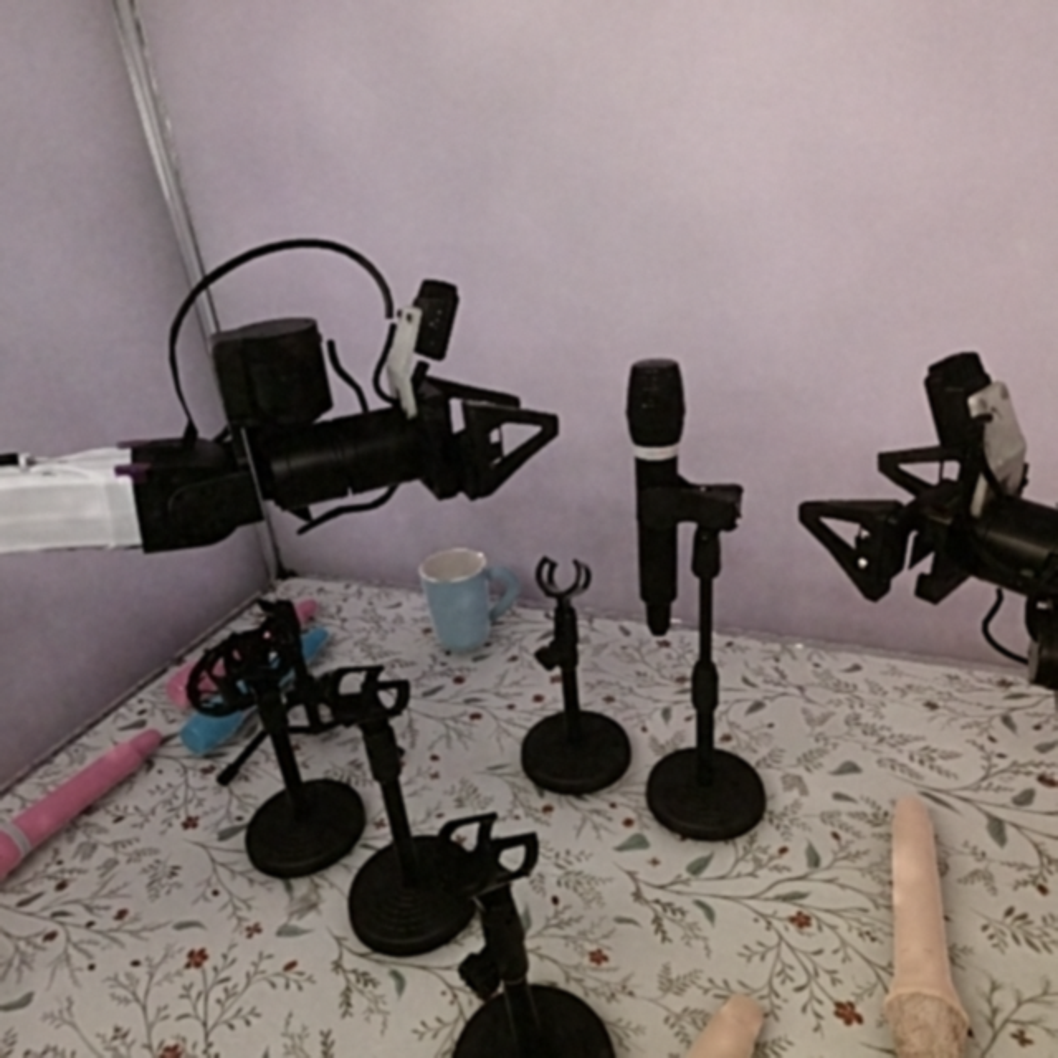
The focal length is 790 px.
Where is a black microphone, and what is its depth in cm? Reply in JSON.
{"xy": [653, 425], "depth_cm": 59.1}
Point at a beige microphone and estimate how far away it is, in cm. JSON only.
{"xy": [919, 908], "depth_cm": 58.6}
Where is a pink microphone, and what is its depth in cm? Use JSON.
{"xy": [63, 799], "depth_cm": 79.2}
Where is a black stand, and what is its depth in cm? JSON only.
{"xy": [529, 1029], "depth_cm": 50.8}
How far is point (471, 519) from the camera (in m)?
1.105
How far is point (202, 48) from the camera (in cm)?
95.3
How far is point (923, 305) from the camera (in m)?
0.767
